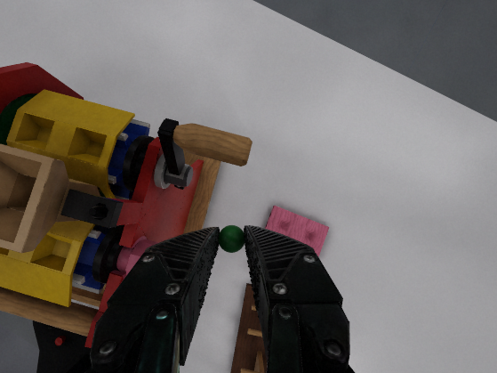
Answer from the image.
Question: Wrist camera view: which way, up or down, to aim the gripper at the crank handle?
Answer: Up

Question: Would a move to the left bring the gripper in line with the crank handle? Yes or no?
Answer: Yes

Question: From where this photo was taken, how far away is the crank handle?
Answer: 5.6in

